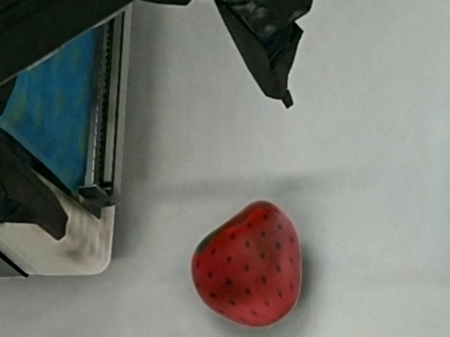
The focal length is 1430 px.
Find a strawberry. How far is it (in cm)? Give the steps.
Pixel: (249, 274)
Endpoints: (207, 305), (298, 236)
Size in the image = sqrt((298 - 207)^2 + (305 - 236)^2) = 114 px
Physical size: about 4.6 cm
Distance from the camera = focal length * physical size / size in the image = 1430 * 4.6 / 114 = 57.7 cm
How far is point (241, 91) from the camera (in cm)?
62.6
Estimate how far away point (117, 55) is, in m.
0.595
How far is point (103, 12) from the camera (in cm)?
26.9
